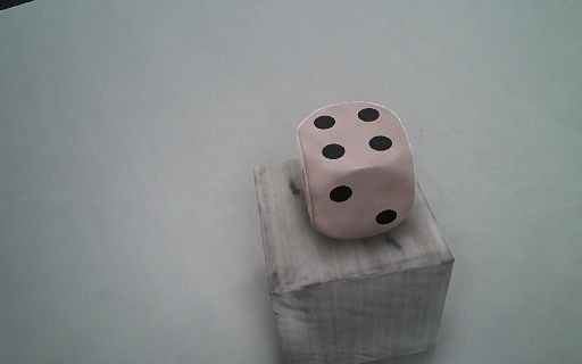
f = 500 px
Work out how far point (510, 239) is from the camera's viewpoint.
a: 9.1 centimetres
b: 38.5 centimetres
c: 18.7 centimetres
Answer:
c
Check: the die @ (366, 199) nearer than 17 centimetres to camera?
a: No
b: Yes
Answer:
b
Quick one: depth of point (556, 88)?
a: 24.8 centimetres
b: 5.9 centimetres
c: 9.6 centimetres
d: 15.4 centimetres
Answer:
a
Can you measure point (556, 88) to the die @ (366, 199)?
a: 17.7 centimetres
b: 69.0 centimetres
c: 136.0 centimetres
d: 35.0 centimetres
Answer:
a
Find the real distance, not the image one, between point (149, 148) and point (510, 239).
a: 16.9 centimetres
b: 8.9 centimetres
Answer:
a
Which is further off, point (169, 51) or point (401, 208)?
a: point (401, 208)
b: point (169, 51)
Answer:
b
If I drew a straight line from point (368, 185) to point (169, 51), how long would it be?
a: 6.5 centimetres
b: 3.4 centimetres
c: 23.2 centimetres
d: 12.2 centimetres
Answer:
c
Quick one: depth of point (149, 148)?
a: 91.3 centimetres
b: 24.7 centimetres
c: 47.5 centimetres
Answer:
b
